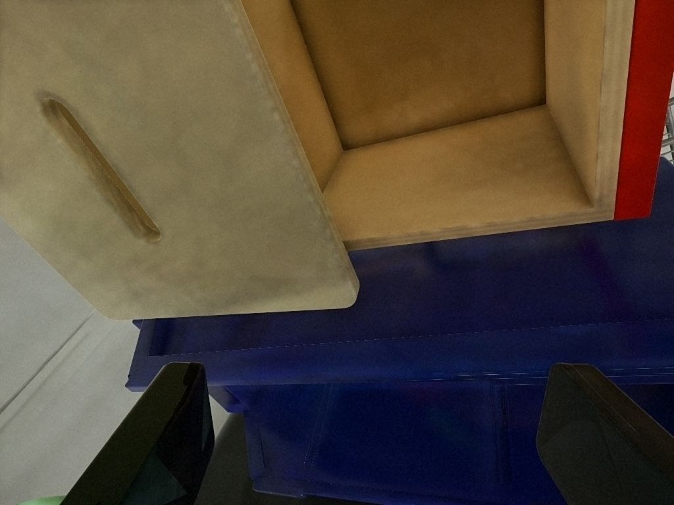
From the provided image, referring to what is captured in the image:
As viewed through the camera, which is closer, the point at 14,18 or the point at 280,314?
the point at 14,18

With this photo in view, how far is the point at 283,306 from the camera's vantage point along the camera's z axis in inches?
6.39

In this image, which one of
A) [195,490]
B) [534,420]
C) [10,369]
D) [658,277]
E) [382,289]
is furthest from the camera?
[10,369]

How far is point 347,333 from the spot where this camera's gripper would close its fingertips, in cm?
8.5

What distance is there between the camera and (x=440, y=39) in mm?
171

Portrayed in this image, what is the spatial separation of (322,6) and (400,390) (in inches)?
9.17

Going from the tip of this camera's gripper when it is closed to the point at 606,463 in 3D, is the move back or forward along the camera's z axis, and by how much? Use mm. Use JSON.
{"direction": "back", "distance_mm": 24}

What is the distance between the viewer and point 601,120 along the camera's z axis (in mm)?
99

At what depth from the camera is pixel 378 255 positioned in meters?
0.210

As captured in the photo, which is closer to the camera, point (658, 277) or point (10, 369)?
point (658, 277)

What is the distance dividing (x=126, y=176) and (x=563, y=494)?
0.151 m

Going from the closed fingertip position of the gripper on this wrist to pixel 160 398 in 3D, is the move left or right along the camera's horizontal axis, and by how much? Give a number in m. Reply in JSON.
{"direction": "left", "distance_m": 0.036}

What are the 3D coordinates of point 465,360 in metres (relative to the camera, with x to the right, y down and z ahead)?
(0.042, 0.035, 0.124)

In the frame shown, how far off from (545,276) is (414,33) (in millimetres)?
121

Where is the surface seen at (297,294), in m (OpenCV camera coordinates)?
(-0.016, 0.017, 0.155)

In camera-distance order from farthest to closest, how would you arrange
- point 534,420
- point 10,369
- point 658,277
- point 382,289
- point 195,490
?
point 10,369 > point 534,420 > point 382,289 > point 658,277 > point 195,490

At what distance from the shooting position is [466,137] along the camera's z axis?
0.590ft

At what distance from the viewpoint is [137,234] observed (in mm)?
156

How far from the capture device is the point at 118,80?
0.362ft

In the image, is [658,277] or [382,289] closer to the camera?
[658,277]

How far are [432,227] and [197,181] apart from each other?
0.272 ft

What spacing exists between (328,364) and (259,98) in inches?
3.86

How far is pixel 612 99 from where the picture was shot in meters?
0.095

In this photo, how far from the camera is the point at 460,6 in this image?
162mm

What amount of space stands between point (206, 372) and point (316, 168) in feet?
0.358

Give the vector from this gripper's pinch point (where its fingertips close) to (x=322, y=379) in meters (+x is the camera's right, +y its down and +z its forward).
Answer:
(-0.013, 0.021, 0.066)

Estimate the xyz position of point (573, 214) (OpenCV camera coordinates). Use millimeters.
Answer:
(73, -12, 117)
